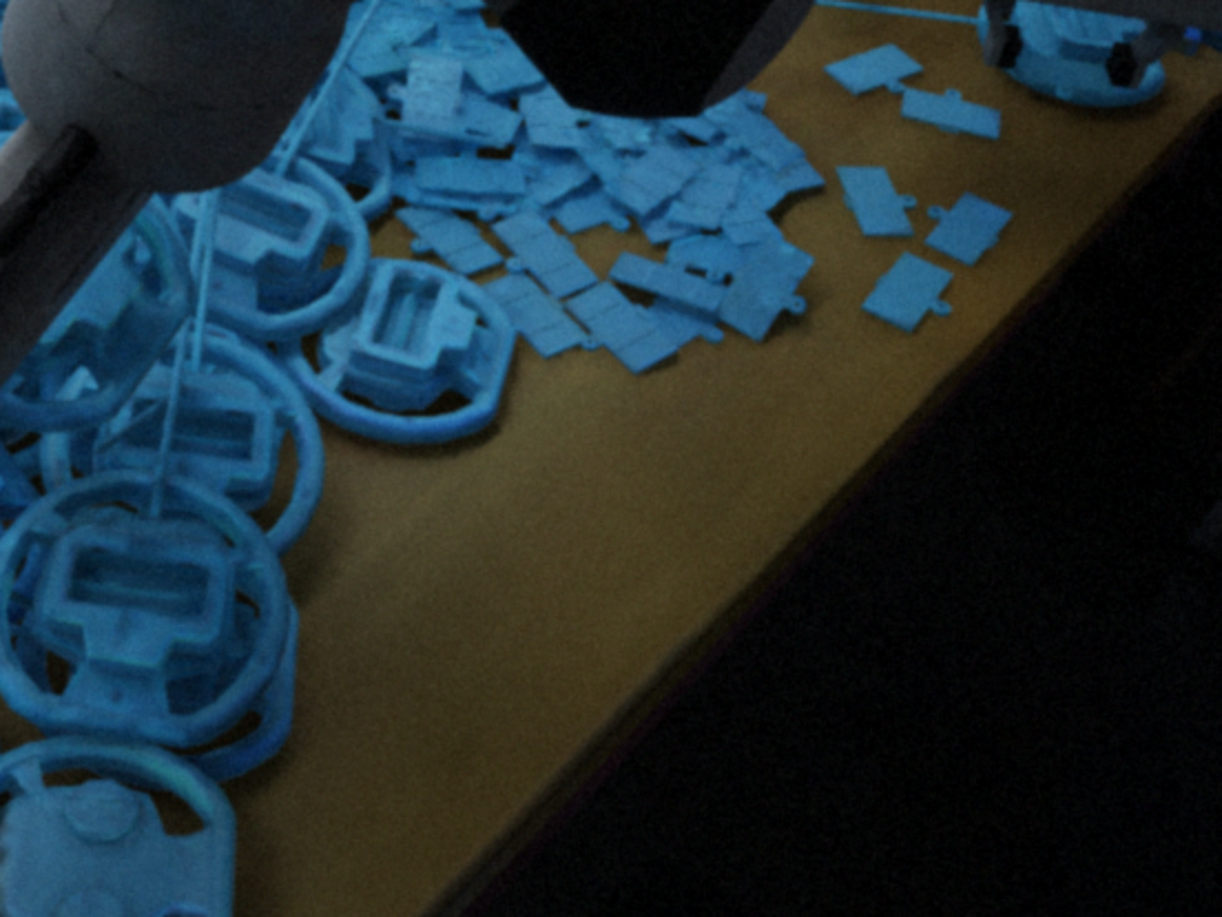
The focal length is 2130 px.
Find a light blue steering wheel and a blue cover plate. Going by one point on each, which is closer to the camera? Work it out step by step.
Light blue steering wheel: at (171, 614), depth ≈ 74.6 cm
Blue cover plate: at (527, 249), depth ≈ 99.3 cm
Compare the depths: 74.6 < 99.3
Closer to the camera: light blue steering wheel
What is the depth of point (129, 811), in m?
0.71
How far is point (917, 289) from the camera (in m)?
1.01
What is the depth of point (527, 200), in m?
1.02
